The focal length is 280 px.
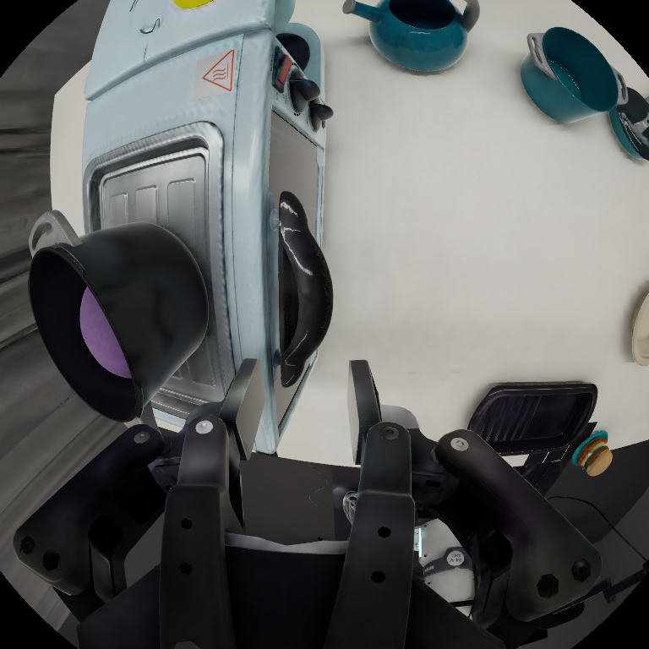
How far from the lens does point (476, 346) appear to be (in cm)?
35.2

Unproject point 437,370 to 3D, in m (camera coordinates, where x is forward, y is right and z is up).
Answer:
(0.378, 0.162, -0.066)

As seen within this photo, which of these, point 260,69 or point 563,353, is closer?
point 260,69

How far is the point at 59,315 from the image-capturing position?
0.452ft

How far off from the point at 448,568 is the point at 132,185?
754 mm

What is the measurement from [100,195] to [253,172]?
152 mm

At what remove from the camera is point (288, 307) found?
18.1 cm

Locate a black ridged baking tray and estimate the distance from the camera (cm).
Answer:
(513,406), 37.3 cm

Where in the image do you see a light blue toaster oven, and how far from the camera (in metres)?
[174,46], 0.099 metres

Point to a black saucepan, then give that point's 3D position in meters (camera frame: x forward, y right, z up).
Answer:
(171, 308), at (0.135, -0.082, 0.008)

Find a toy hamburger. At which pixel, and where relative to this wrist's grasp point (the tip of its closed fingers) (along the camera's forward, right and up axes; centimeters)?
(597, 453), offset (21.0, 54.9, -23.4)

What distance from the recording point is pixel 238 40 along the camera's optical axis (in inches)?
3.93

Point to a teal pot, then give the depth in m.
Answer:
(537, 88), 0.175 m

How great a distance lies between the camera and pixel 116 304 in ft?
0.328

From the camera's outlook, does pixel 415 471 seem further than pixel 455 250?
No

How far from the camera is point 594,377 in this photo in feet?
1.051

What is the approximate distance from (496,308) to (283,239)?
30.5cm

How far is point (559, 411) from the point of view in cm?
35.8

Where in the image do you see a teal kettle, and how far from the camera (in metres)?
(397,35), 0.173 metres

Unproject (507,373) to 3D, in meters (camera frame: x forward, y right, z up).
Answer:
(0.357, 0.275, -0.074)

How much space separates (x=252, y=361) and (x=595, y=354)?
1.693ft

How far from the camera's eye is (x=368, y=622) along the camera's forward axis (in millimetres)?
25

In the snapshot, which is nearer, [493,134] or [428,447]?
[428,447]
